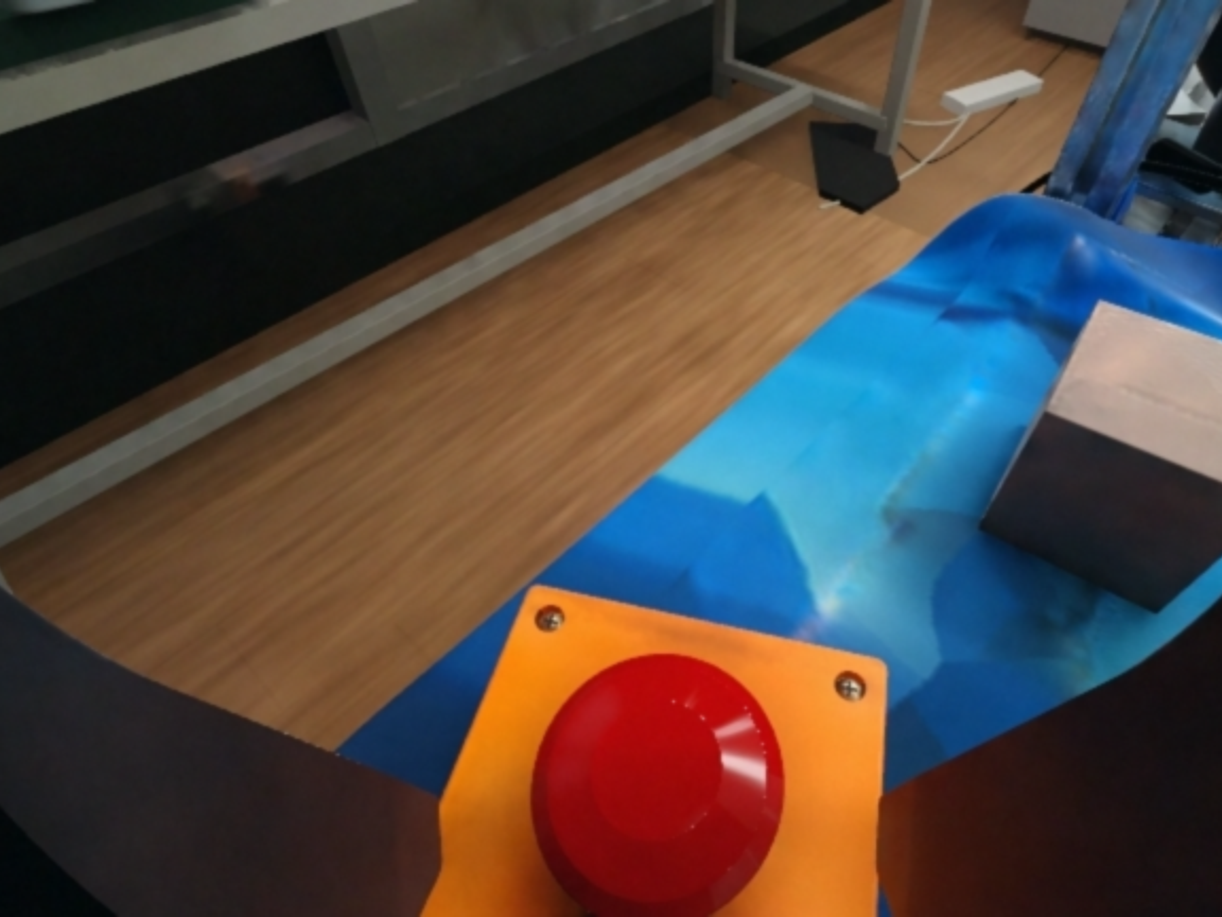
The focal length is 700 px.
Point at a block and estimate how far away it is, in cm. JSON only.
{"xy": [1165, 406], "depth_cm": 19.4}
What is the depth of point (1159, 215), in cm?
36.5
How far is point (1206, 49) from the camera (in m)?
0.358
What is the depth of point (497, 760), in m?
0.130
